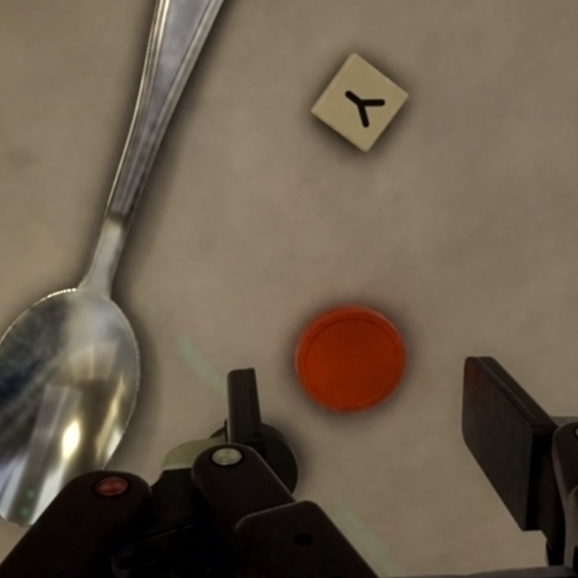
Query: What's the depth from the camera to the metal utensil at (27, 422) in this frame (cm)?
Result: approximately 21.1 cm
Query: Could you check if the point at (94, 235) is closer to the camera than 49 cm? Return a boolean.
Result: true
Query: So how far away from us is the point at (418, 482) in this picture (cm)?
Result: approximately 23.8 cm
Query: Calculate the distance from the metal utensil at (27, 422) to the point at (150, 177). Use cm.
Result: approximately 8.1 cm
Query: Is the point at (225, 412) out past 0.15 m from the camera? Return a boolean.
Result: true
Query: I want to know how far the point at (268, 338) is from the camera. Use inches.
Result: approximately 8.6 in
